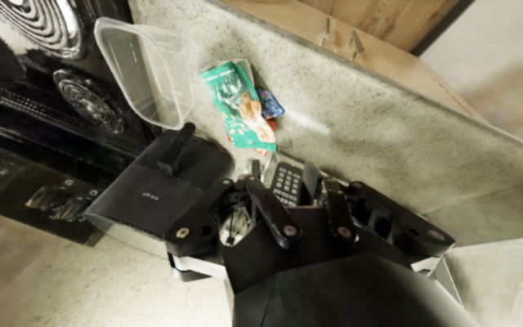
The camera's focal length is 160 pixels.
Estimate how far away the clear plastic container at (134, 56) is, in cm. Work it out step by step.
Real span ≈ 15.4 cm
Opposite edges: (118, 84), (185, 49)
Span in the image = sqrt((185 - 118)^2 + (84 - 49)^2) = 76 px
Distance from the camera = focal length * real span / span in the image = 160 * 15.4 / 76 = 32.4 cm
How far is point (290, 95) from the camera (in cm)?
33.7
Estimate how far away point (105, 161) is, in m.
0.543
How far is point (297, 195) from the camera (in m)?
0.367
